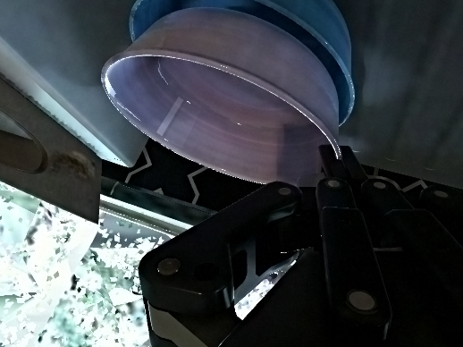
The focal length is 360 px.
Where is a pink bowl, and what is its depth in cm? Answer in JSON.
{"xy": [191, 75], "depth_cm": 20.3}
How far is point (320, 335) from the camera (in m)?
0.071
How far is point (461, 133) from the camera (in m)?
0.226
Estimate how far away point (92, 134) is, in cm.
34.2
